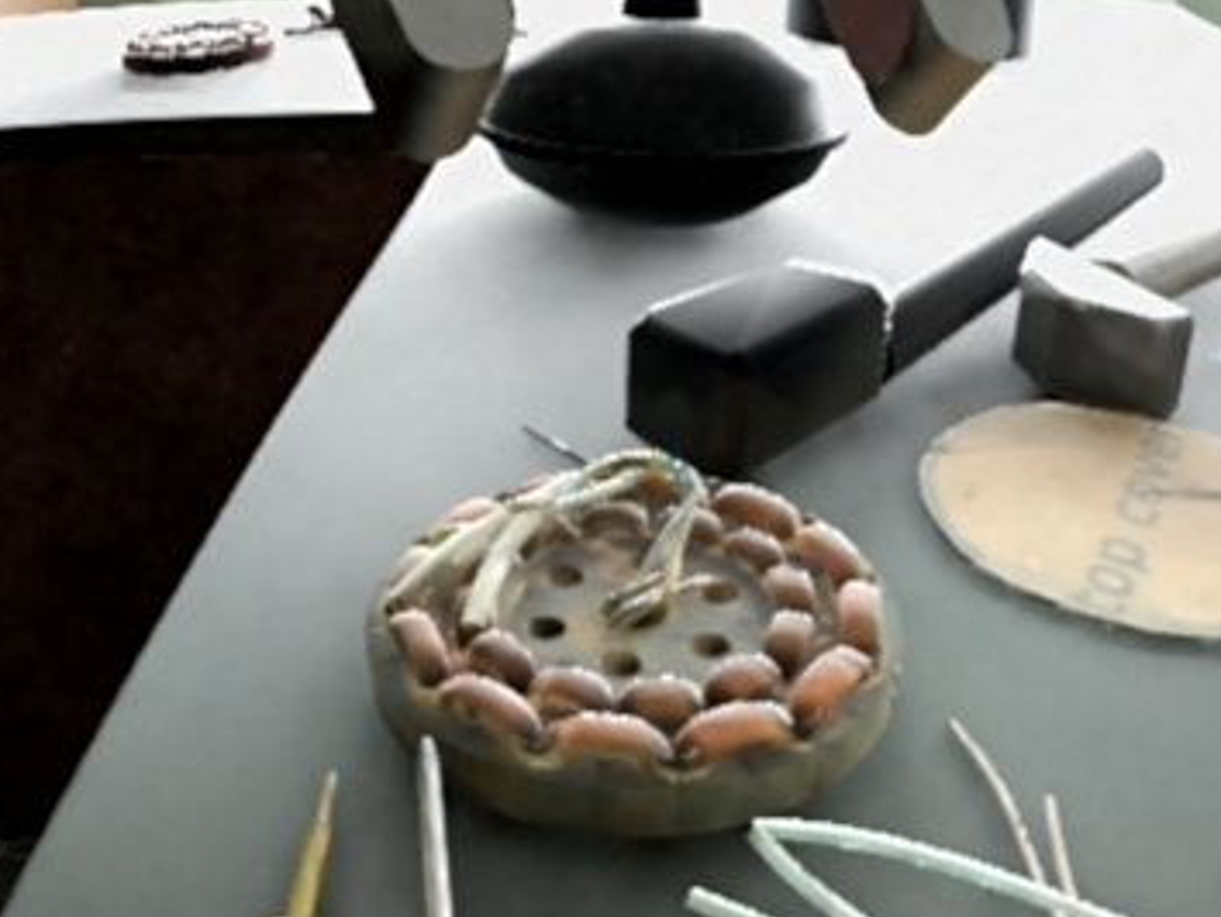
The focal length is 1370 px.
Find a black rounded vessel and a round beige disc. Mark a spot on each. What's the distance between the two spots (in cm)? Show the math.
Black rounded vessel: at (660, 105), depth ≈ 58.8 cm
Round beige disc: at (1126, 494), depth ≈ 42.6 cm
Difference in the image plane ≈ 23.0 cm
Depth difference = 58.8 - 42.6 = 16.2 cm
Distance = √(difference in the image plane² + depth difference²) = √(23.0² + 16.2²) = 28.1 cm
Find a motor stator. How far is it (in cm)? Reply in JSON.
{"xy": [525, 639], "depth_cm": 32.7}
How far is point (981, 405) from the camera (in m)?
0.490
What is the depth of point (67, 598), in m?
1.138
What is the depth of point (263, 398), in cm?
102.2
